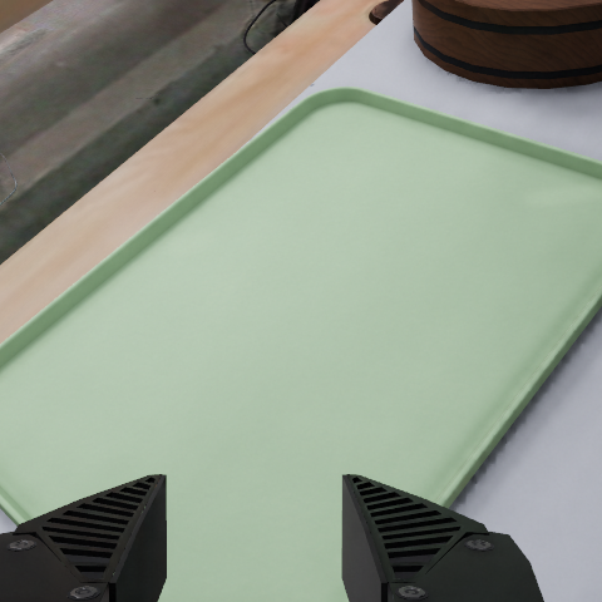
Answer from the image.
<question>Tell me how to nudge the arm so it's aiming right at the spot at column 533, row 334.</question>
<answer>Right 5.6 inches, up 1.3 inches</answer>
<question>What left/right and up/down correction puts the spot at column 20, row 335 dead ahead of the jaws?</question>
<answer>Left 5.7 inches, up 1.1 inches</answer>
<question>Relative to the hand, does the spot at column 215, row 321 fall on the left or right?</question>
<answer>Left</answer>
<question>wrist view, fingers at the spot at column 215, row 321, up or down?</question>
<answer>Up</answer>
